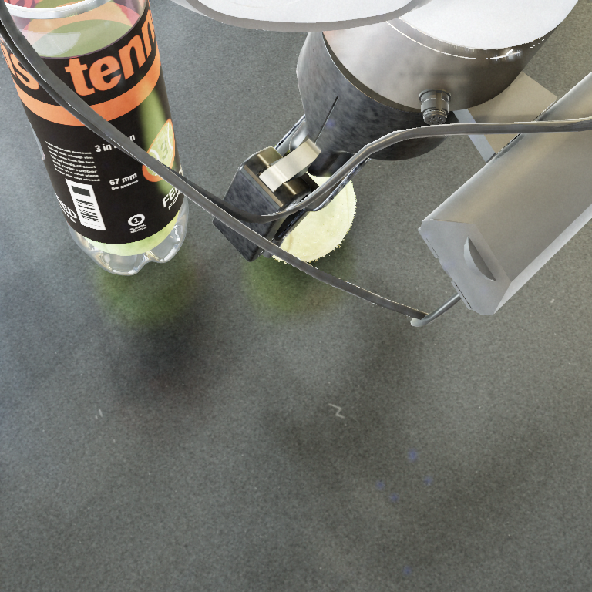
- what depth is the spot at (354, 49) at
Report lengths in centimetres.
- 37.7 cm
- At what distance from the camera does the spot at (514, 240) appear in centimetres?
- 38.2 cm
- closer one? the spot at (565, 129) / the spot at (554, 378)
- the spot at (565, 129)
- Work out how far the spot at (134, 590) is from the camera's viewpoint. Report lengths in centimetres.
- 52.6 cm
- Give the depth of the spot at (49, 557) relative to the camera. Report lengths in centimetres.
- 53.6 cm
